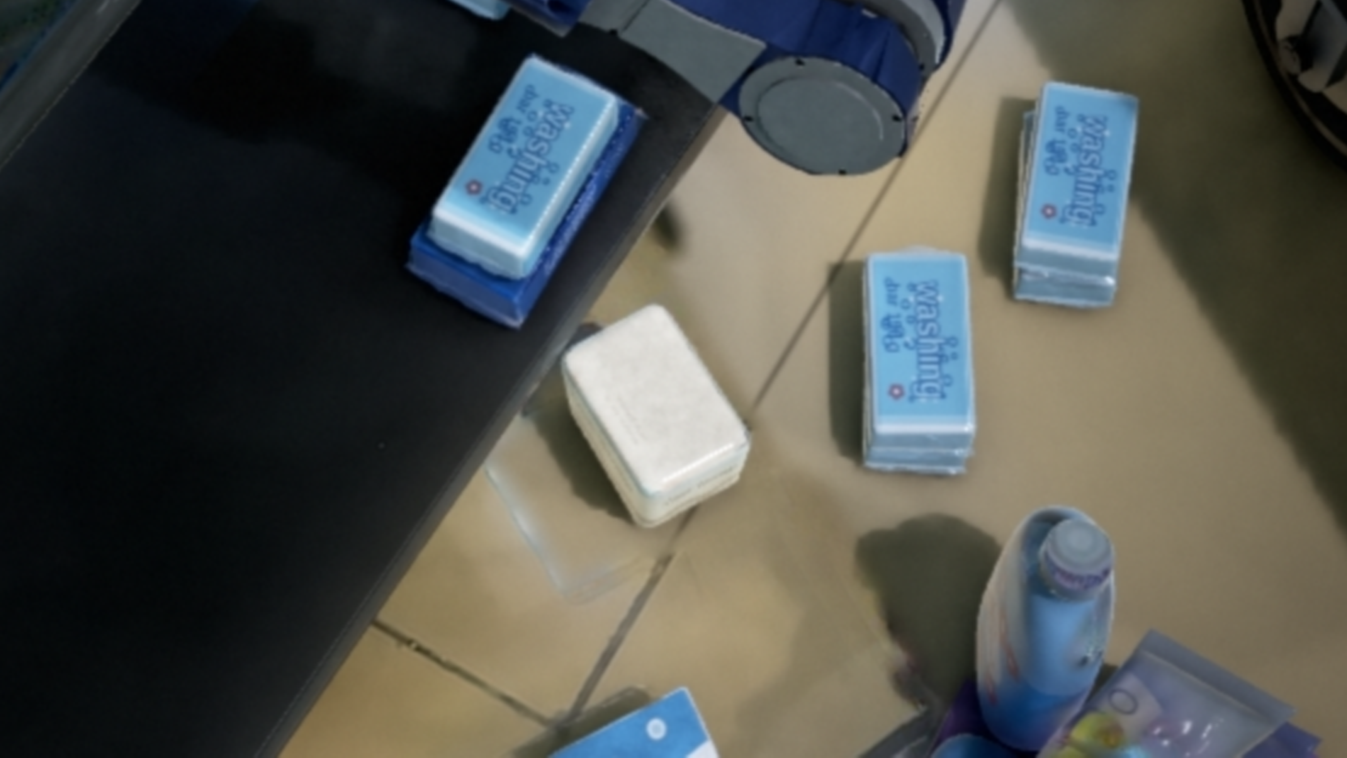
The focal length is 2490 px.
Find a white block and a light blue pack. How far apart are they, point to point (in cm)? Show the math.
White block: at (652, 380), depth ~ 117.3 cm
Light blue pack: at (540, 127), depth ~ 118.9 cm
Offset across the image ~ 13.1 cm
Depth offset = 118.9 - 117.3 = 1.6 cm
Straight-line distance = sqrt(offset across the image**2 + depth offset**2) = sqrt(13.1**2 + 1.6**2) = 13.2 cm
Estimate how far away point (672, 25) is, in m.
0.831
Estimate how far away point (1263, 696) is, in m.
1.074
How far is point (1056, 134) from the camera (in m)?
1.270
